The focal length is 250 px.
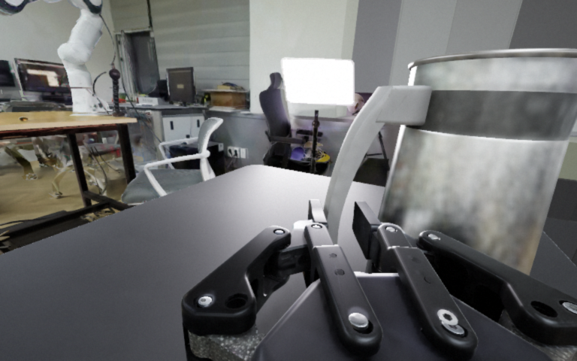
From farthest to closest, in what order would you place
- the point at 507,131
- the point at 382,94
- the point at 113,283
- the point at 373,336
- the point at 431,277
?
the point at 113,283 → the point at 382,94 → the point at 507,131 → the point at 431,277 → the point at 373,336

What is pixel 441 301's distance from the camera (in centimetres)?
7.6

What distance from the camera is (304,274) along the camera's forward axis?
0.125 metres

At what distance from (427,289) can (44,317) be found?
13.12 inches

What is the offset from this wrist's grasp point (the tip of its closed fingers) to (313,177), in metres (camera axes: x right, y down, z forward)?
(0.037, -0.030, 0.509)

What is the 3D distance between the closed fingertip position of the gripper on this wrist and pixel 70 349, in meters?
0.250

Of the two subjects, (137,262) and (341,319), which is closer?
(341,319)

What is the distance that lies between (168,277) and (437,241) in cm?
29.0

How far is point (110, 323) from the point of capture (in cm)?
23.2

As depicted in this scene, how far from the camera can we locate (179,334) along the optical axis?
8.82 inches

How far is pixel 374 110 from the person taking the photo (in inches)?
5.18

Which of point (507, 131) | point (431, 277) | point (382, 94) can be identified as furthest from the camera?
point (382, 94)

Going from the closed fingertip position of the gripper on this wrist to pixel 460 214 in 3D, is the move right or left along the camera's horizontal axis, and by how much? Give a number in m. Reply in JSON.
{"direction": "right", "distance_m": 0.055}

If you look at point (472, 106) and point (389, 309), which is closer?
point (389, 309)

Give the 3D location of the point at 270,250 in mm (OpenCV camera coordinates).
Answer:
(-8, 30, 106)

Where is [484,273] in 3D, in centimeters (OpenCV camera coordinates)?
(7.7, 3.7, 9.7)

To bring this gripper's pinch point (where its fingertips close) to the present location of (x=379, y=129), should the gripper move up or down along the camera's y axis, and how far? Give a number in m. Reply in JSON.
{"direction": "up", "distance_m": 0.050}

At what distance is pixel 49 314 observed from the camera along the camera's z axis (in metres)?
0.239

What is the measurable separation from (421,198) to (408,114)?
0.047 metres

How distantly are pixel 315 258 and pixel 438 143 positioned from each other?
8.8cm

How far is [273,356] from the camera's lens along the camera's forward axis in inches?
2.50

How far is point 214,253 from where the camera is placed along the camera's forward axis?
1.113 ft

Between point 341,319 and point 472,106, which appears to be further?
point 472,106

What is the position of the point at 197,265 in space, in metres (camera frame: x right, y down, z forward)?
(-0.117, 0.109, 0.316)

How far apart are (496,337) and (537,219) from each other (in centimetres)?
8.5

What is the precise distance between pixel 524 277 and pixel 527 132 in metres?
0.063

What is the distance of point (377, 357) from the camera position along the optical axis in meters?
0.064
